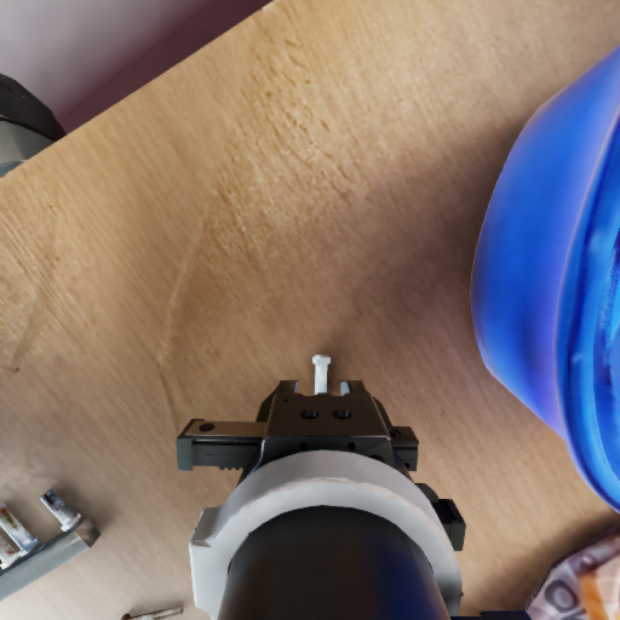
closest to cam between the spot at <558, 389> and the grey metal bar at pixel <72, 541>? the spot at <558, 389>
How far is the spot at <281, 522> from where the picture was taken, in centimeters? 6.4 centimeters
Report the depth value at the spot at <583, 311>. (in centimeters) 8.6 centimeters
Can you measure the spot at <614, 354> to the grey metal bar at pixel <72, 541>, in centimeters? 39.1 centimeters
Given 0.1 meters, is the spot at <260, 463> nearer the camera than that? yes
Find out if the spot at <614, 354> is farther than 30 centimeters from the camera no
